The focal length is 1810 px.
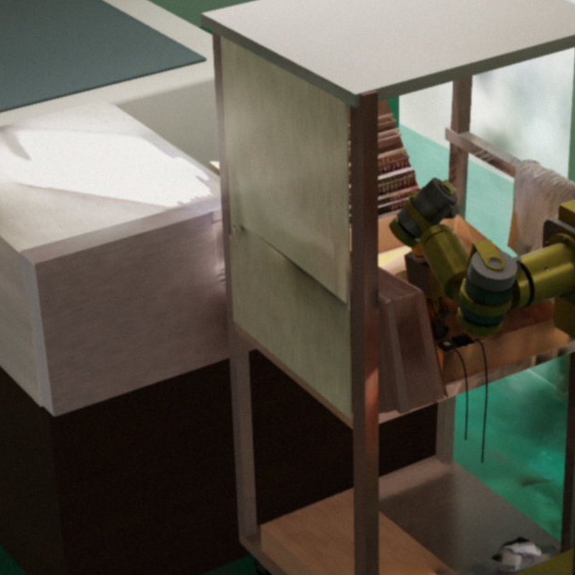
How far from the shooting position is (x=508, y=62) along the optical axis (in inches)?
153.90

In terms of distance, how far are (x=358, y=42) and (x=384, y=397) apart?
801 mm

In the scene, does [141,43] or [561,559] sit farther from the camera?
[141,43]

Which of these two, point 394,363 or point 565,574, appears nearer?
point 394,363

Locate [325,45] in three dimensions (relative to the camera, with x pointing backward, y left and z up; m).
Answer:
(-3.967, -0.083, 0.528)

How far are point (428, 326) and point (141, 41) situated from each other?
1909 millimetres

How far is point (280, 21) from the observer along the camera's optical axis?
13.493ft

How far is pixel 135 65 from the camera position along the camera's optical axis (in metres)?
5.410

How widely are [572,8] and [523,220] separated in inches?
22.57

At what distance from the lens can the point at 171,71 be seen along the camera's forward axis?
538.8cm

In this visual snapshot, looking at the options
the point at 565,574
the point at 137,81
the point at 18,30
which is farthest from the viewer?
the point at 18,30

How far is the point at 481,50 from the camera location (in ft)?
12.848

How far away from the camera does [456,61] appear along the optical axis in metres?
3.861

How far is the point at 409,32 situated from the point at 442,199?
1.369ft

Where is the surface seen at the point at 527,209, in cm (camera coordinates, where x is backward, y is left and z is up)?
(-443.3, -58.7, 19.0)

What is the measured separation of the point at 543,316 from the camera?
4451 millimetres

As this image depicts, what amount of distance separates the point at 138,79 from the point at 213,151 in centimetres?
31.4

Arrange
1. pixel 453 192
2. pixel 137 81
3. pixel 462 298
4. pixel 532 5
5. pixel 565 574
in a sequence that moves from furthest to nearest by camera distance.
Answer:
pixel 137 81 > pixel 565 574 > pixel 532 5 > pixel 453 192 > pixel 462 298

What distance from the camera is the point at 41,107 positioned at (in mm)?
5165

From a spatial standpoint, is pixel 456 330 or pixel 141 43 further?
pixel 141 43

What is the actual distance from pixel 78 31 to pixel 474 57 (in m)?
2.119

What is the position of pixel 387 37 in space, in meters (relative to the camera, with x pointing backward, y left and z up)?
(-4.003, -0.220, 0.551)

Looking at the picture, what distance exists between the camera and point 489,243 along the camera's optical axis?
363.3 centimetres
